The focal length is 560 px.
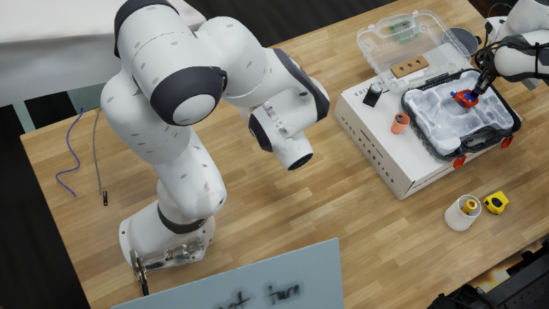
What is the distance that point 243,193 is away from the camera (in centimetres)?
150.4

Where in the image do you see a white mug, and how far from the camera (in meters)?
[455, 214], 1.482 meters

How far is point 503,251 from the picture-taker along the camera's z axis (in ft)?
4.954

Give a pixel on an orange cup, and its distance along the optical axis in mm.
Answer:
(400, 126), 1487 mm

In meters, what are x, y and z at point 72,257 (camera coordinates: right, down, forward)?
(-0.487, 0.249, 1.360)

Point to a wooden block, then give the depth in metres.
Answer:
[394, 69], 1.626 metres

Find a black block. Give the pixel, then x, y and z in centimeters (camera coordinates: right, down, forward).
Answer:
(372, 95), at (26.4, -15.9, 152.5)

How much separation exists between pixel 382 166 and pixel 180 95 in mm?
880

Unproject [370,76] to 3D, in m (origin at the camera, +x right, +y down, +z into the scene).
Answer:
(0.301, -0.243, 1.767)

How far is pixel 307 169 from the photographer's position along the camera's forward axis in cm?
156.6

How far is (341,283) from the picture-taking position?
103.3 centimetres

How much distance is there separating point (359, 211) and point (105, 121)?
74.1 centimetres

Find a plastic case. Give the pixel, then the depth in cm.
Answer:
(376,41), 168.2 cm

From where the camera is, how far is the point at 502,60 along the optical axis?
1188mm

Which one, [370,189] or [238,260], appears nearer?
[238,260]

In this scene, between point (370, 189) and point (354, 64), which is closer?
point (370, 189)

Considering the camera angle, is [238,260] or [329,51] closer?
[238,260]

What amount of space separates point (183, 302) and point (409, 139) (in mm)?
839

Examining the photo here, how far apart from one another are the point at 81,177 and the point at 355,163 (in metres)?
0.743

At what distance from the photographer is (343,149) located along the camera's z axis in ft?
5.297

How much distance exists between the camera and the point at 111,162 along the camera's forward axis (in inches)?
59.20

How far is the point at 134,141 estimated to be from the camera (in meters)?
0.922
